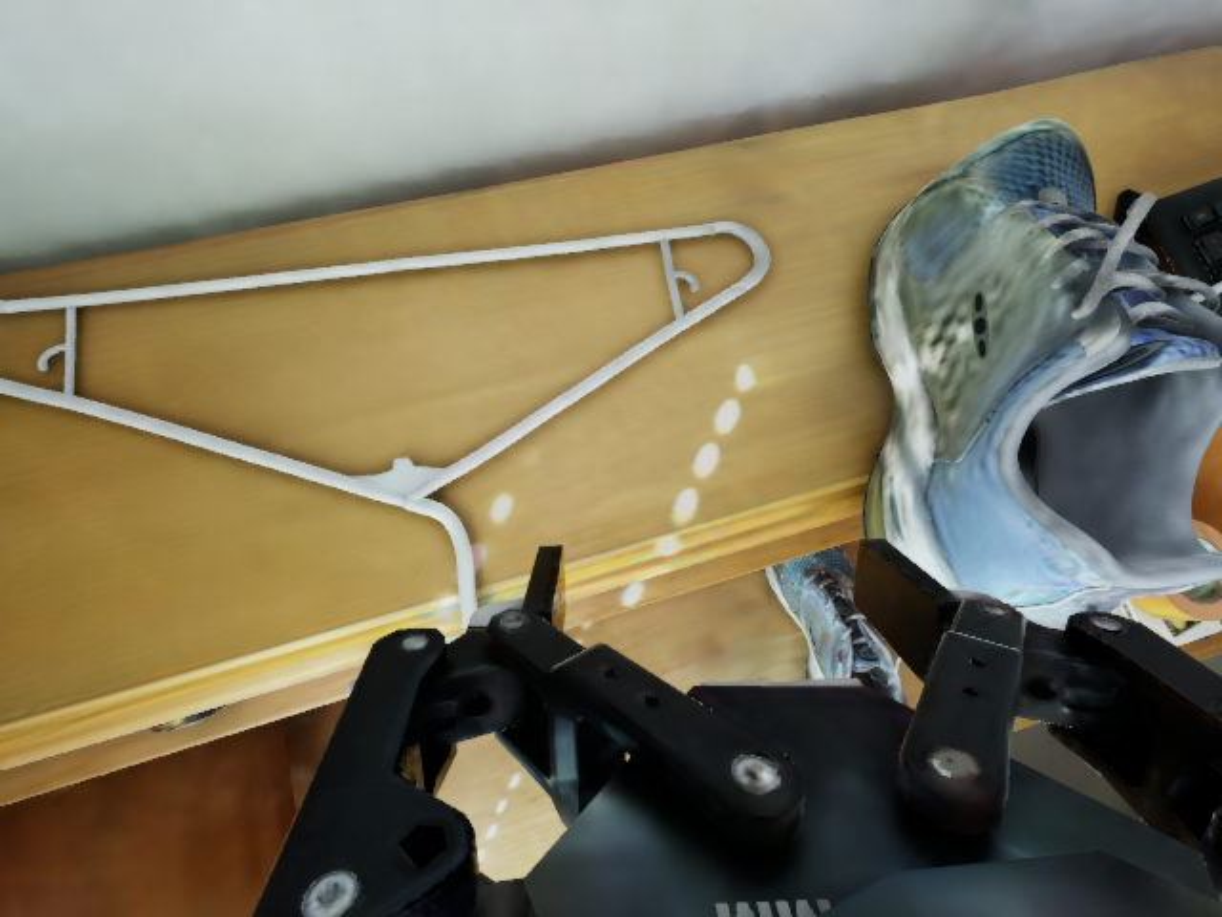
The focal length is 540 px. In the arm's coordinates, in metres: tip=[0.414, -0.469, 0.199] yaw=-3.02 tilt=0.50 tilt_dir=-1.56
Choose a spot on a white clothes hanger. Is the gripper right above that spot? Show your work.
White clothes hanger: pixel (413, 491)
Spot straight below the gripper: (651, 565)
Error right in the image ~ -0.114 m
Error up in the image ~ 0.036 m
Image right, in the arm's axes = (cos(yaw), sin(yaw)) = (cos(-3.02), sin(-3.02)) = (-0.993, -0.121)
Image up, in the arm's axes = (-sin(yaw), cos(yaw)) = (0.121, -0.993)
Move = error right * image right + error up * image up = -0.114 * (-0.993, -0.121) + 0.036 * (0.121, -0.993) = (0.118, -0.022) m
New position = tip + move = (0.414, -0.469) + (0.118, -0.022) = (0.532, -0.491) m
Length of the move = sqrt(0.118**2 + (-0.022)**2) = 0.120 m
Lined up (within 0.02 m)? 0.120 >= 0.02, so no
